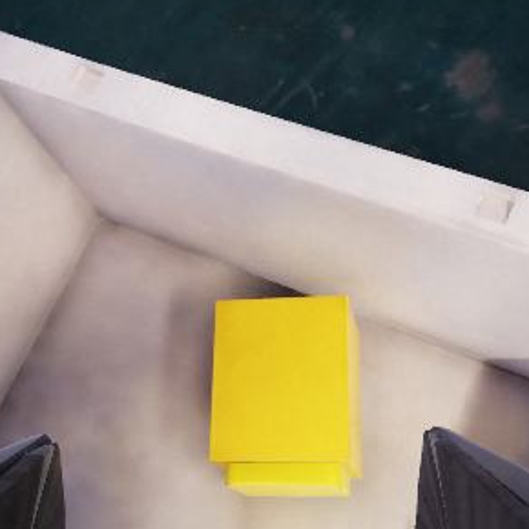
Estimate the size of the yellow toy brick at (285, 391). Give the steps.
Actual span ≈ 4.7 cm
Opposite edges: (285, 297), (285, 496)
Span in pixels = 496 - 297 = 199 px
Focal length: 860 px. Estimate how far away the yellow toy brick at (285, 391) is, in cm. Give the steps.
Depth = focal length · actual span / span in pixels = 860 · 4.7 / 199 = 20.3 cm
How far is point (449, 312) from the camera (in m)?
0.20
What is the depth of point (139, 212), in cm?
23.7
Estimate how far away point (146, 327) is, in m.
0.24
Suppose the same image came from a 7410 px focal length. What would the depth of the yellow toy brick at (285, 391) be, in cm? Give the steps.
Depth = focal length · actual span / span in pixels = 7410 · 4.7 / 199 = 175.0 cm
